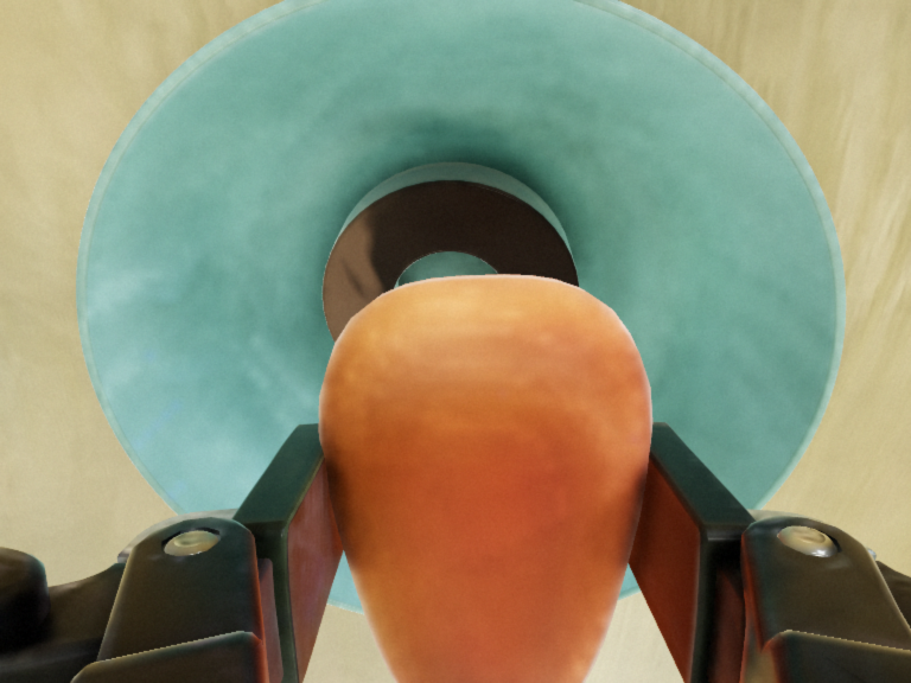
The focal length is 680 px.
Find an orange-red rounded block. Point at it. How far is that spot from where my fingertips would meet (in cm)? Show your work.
Where the fingertips would meet: pixel (481, 471), depth ≈ 11.5 cm
Orange-red rounded block: pixel (514, 544), depth ≈ 9.6 cm
Ahead = object depth − fingertip depth = 9.6 − 11.5 = -1.9 cm
Right of the fingertips ≈ 0.4 cm
Down from the fingertips ≈ 0.7 cm
Distance = √(ahead² + right² + down²) = √((-1.9)² + 0.4² + 0.7²) = 2.1 cm
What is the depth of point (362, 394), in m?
0.087
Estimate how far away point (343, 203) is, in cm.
20.2
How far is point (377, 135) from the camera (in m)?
0.190
